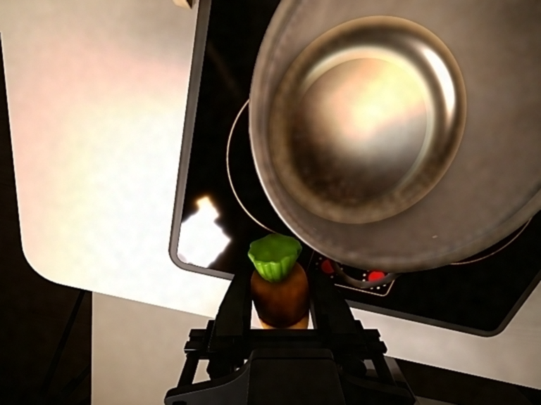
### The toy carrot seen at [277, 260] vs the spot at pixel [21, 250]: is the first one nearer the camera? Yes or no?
yes

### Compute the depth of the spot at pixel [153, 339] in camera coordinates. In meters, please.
0.329 m.

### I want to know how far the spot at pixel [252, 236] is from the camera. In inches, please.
That's 5.4 in.

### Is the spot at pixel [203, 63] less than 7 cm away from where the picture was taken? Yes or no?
no

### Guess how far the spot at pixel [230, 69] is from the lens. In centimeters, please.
The camera is 10.9 cm from the spot at pixel [230, 69].

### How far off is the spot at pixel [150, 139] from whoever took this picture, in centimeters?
Depth: 12.3 cm.

